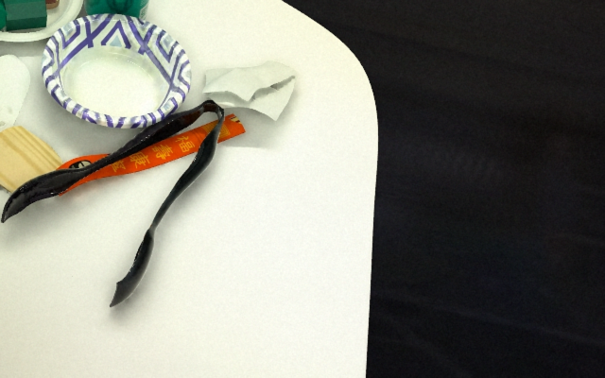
Find the distance between the surface at x=516, y=200 and the camera.
=> I'd say 2.84 m.
Estimate the real-world distance between the surface at x=262, y=166 and the patterned paper bowl at x=124, y=65.
=> 0.18 m or so.
Not the pixel distance, the real one: how far is the crumpled white tissue at x=254, y=92 from the surface at x=366, y=287?
=> Around 0.23 m, point to point.
Between the surface at x=131, y=40 and the surface at x=373, y=127, what's the distance?
=> Somewhere around 0.27 m.
